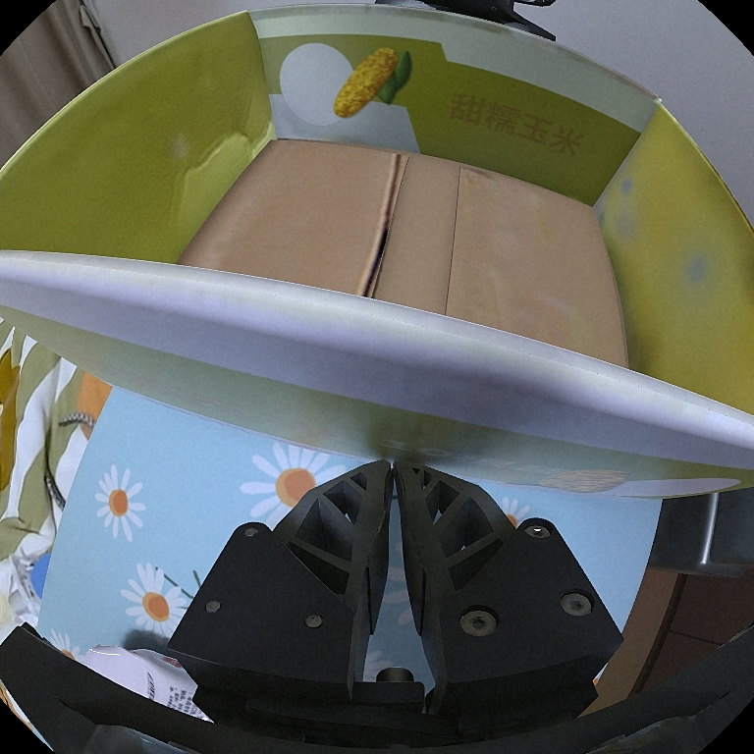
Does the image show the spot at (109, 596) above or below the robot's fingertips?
below
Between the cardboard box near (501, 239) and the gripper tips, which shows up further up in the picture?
the cardboard box near (501, 239)
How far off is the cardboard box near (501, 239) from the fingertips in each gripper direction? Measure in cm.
right 7.1 cm, up 10.2 cm and forward 11.1 cm
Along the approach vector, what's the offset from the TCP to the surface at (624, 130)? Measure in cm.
8.9 cm
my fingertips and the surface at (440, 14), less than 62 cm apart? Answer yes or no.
yes
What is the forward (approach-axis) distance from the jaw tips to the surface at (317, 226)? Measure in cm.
9.9 cm
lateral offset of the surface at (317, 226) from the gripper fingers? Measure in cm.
left 4.6 cm
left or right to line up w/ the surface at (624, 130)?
right
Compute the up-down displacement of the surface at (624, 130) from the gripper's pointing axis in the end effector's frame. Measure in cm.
up 19.8 cm
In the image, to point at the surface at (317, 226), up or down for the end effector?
up
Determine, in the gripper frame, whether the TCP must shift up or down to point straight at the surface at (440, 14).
up
